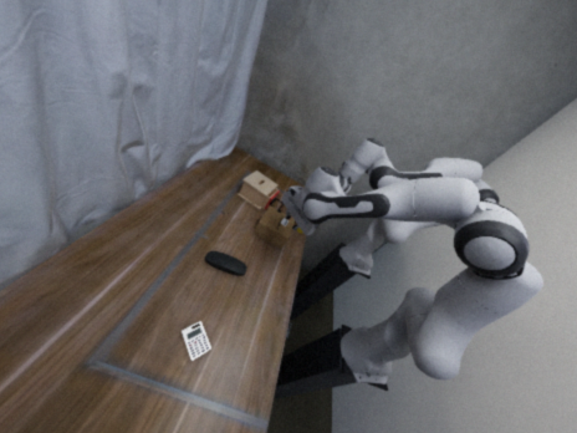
The cardboard box at (269, 228) is how far from the camera?

Around 89.7cm

Which is at a greater distance from the camera, pixel (213, 123) or the calculator at (194, 349)?

Pixel (213, 123)

How far would I have to move to get from the dark grey glasses case at (220, 263) to the wooden drawer box at (261, 189) in a straight line?

Around 44.4cm

Report the depth value at pixel (438, 113).

Around 104.4cm

If you stretched a string from pixel (258, 197) straight to the calculator at (194, 349), how long would it be?

Around 69.0cm

What distance separates the wooden drawer box at (261, 189) from the camera?

Around 102.1cm

